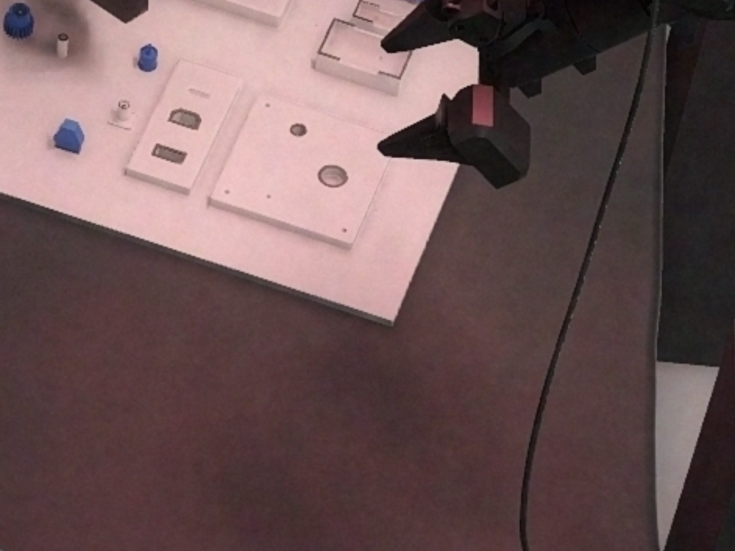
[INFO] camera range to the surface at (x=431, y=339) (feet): 9.1
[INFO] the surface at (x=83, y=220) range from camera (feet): 9.1
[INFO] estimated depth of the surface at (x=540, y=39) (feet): 8.0
